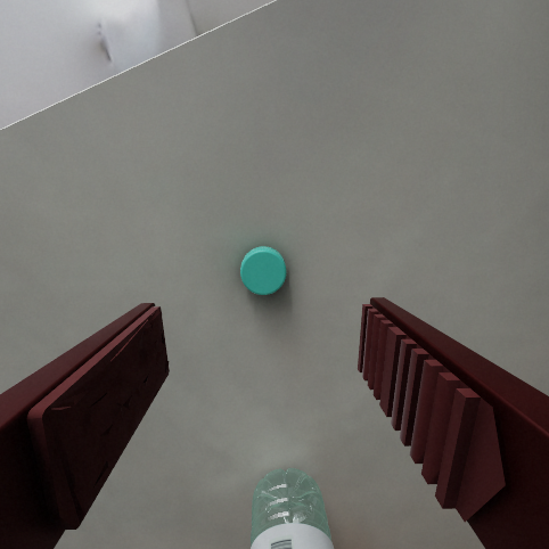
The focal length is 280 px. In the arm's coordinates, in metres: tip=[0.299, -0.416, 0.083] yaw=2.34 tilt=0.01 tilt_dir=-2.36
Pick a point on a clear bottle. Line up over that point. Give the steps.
Clear bottle: pixel (283, 540)
Going straight down, the gripper lands at: (263, 267)
Offset right in the image ≈ 0.009 m
Offset up in the image ≈ -0.186 m
Image right, in the arm's axes = (cos(yaw), sin(yaw)) = (cos(2.34), sin(2.34)) = (-0.696, 0.718)
Image up, in the arm's axes = (-sin(yaw), cos(yaw)) = (-0.718, -0.696)
Move = offset right · image right + offset up · image up = 0.009 · (-0.696, 0.718) + (-0.186) · (-0.718, -0.696) = (0.127, 0.136) m
Target = tip + move = (0.299, -0.416) + (0.127, 0.136) = (0.426, -0.280) m
Distance to move = √(0.127² + 0.136²) = 0.186 m
Already lined up (within 0.02 m)? 0.186 ≥ 0.02, so no
